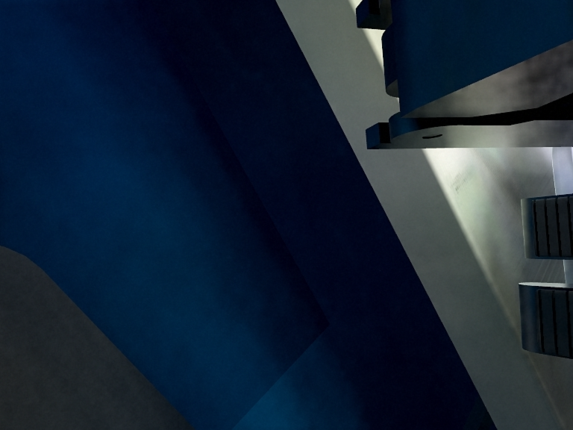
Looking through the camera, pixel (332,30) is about 17.6 centimetres away.
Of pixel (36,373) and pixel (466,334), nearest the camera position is pixel (466,334).
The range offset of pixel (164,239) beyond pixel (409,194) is 64.8 centimetres.
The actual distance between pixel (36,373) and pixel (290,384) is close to 70.5 centimetres.
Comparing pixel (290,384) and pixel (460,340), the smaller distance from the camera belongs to pixel (460,340).
